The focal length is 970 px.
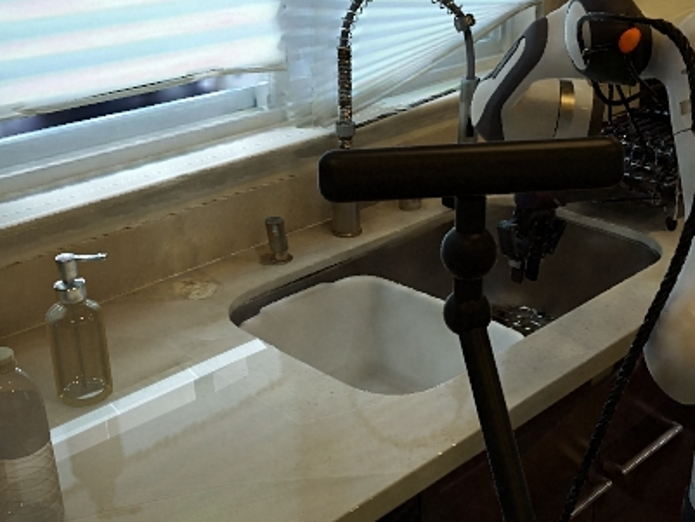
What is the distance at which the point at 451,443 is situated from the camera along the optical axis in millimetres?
1115

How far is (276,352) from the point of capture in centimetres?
131.9

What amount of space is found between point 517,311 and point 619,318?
527mm

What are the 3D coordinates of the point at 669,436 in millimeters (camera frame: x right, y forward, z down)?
(507, 1505, 275)

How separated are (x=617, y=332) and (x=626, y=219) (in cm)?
43.9

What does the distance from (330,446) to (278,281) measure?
47.2cm

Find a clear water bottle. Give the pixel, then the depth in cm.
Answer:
(19, 507), 96.2 cm

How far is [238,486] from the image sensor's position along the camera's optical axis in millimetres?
1052

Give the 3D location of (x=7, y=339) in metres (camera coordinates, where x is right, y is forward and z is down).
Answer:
(-0.480, 1.375, 0.110)

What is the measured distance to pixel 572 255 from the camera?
5.892 ft

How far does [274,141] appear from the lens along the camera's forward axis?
5.376 feet

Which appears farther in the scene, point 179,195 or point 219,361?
point 179,195

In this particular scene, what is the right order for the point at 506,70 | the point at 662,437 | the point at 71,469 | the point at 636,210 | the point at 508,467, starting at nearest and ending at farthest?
the point at 508,467, the point at 71,469, the point at 506,70, the point at 662,437, the point at 636,210

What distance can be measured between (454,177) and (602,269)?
4.229 feet

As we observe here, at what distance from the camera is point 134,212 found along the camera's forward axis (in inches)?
57.96

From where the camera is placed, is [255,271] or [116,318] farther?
[255,271]

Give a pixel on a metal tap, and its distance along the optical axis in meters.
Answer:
(347, 123), 1.615 meters

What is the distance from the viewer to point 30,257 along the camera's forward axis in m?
1.374

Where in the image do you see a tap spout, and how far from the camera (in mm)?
(468,92), 1501 mm

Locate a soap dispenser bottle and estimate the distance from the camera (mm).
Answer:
(71, 330), 1159 mm

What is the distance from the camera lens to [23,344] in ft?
4.461
